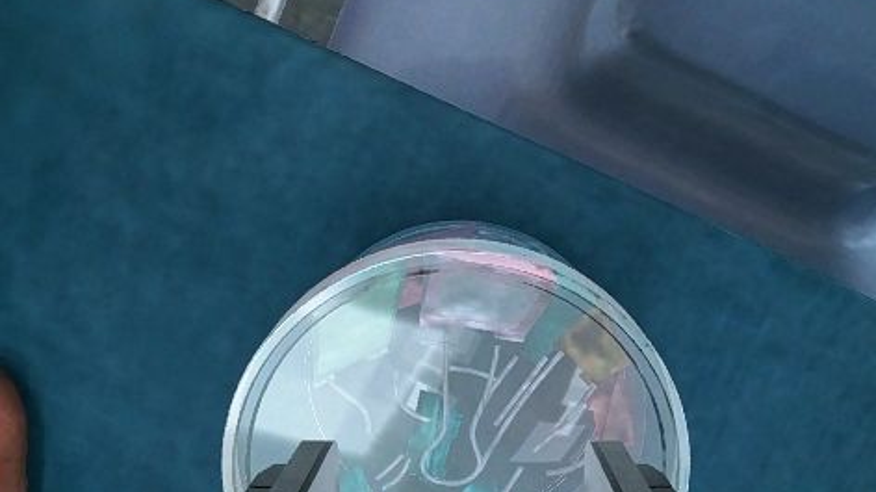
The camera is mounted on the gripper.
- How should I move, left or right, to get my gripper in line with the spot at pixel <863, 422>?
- Right, judging by the image.
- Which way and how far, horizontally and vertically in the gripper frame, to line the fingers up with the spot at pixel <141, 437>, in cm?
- It's 10 centimeters to the left and 2 centimeters down in the gripper's frame.
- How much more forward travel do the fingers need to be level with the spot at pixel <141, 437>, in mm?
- Estimated 81 millimeters.
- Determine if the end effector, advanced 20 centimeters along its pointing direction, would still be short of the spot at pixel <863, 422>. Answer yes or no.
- no
